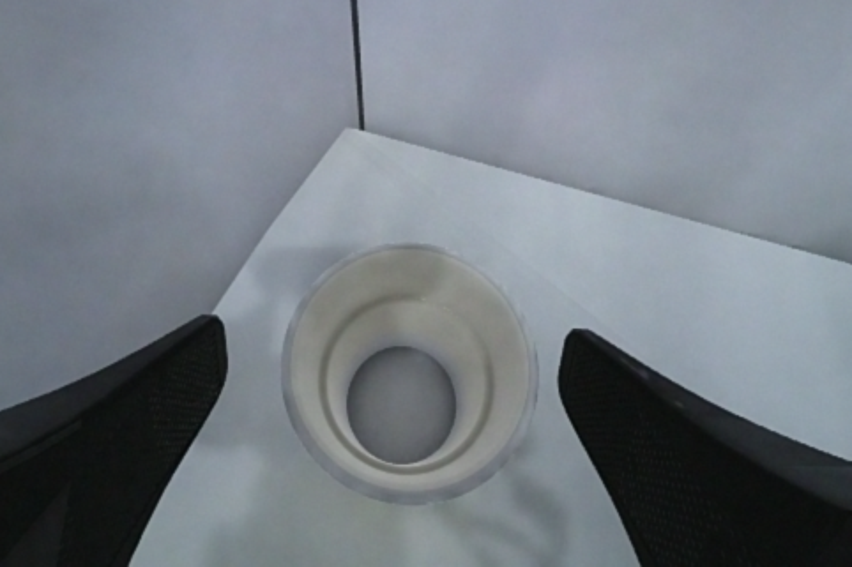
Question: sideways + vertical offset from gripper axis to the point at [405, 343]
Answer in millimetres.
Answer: right 5 and down 38

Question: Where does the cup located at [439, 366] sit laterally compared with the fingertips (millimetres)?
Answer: right 20

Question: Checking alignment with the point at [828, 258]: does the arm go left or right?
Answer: right

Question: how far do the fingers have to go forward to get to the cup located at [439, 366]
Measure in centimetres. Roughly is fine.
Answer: 5

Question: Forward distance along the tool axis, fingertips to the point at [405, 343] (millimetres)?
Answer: 58

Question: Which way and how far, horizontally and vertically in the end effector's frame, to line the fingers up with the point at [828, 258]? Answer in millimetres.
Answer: right 263 and down 20

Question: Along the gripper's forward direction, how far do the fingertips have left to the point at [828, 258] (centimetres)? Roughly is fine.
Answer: 12

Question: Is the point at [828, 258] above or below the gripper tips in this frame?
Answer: above

